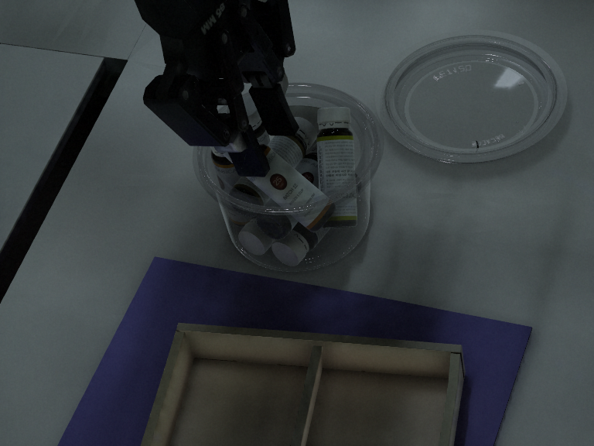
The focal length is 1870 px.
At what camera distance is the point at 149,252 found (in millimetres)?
1257

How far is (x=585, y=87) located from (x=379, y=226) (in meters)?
0.191

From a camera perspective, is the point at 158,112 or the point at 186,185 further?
the point at 186,185

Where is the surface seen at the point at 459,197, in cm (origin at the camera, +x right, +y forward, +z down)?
(10.9, 126.1, -1.7)

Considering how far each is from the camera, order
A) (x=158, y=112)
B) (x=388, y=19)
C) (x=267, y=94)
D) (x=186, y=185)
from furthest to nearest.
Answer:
1. (x=388, y=19)
2. (x=186, y=185)
3. (x=267, y=94)
4. (x=158, y=112)

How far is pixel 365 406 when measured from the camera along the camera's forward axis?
114.6 cm

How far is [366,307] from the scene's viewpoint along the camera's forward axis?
120.1cm

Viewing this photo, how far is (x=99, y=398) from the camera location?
1174mm

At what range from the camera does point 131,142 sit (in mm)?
1331

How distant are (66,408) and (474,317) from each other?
0.263 metres

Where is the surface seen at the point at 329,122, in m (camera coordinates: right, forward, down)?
(0.021, 1.219, -0.065)

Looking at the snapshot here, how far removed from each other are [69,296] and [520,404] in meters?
0.308

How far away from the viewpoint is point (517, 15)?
137.9 cm

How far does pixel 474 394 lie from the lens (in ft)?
3.754

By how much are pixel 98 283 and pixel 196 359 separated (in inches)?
4.00

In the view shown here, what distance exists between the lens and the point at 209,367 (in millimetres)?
1179
